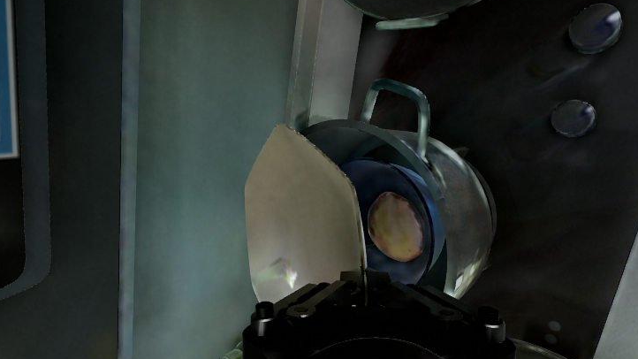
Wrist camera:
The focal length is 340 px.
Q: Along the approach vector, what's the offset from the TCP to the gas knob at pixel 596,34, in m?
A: Estimated 0.139 m.
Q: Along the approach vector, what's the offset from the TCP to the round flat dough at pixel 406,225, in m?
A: Estimated 0.196 m.
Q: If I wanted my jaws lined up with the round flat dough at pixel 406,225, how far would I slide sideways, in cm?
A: Around 6.3 cm right.
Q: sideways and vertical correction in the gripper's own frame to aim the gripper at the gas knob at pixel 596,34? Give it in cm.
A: Go 24.2 cm right and 20.8 cm up.
